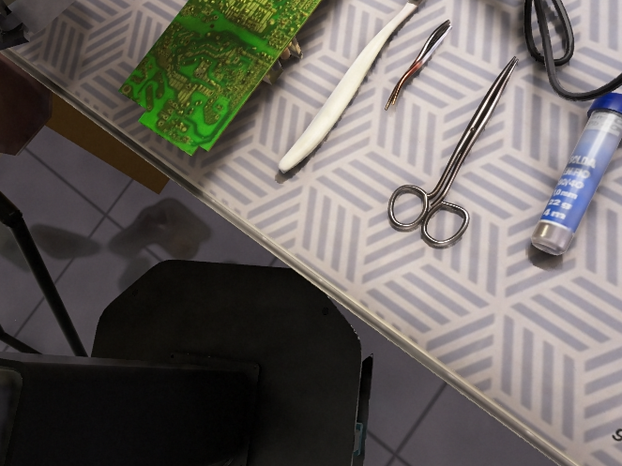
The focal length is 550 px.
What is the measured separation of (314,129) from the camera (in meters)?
0.413

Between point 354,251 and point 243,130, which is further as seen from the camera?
point 243,130

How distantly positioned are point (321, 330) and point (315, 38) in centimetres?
59.2

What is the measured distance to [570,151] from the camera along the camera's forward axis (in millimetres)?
371

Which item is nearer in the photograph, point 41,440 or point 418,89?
point 418,89

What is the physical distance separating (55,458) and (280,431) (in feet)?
1.546

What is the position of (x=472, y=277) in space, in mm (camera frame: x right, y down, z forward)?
(107, 29, 367)

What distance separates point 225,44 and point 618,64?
0.912ft

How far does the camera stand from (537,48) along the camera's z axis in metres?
0.395

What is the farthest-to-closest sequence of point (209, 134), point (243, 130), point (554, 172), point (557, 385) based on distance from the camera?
point (243, 130), point (209, 134), point (554, 172), point (557, 385)

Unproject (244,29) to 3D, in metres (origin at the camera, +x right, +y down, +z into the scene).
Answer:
(-0.050, -0.154, 0.416)

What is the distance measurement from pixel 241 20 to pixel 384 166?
0.157 metres

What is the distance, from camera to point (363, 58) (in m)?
0.415

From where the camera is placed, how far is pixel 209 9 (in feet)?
1.409

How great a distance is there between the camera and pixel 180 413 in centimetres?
71.9

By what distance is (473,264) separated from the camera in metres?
0.369

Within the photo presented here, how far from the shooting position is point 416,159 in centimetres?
39.8
